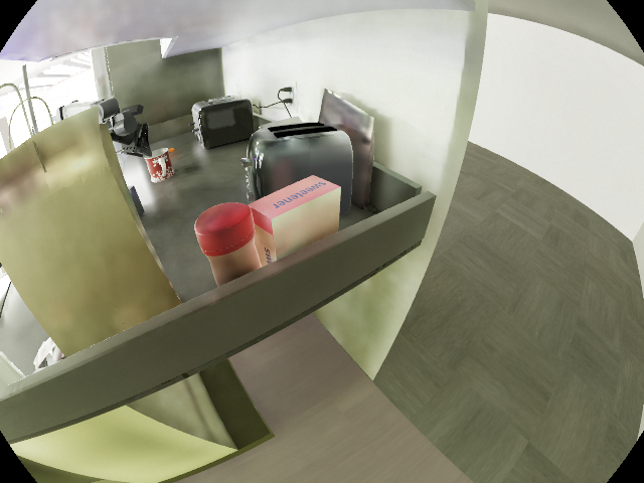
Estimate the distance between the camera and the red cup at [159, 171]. About 72.9cm.
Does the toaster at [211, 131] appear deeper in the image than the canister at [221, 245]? Yep.
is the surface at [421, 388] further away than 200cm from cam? Nope.
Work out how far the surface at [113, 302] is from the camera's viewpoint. About 28.8cm.
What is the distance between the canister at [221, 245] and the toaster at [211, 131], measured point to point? About 84.5cm.
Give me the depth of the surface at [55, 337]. About 22.2cm.
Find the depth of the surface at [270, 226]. About 30.0cm.
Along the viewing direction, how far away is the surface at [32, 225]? About 17.5cm.
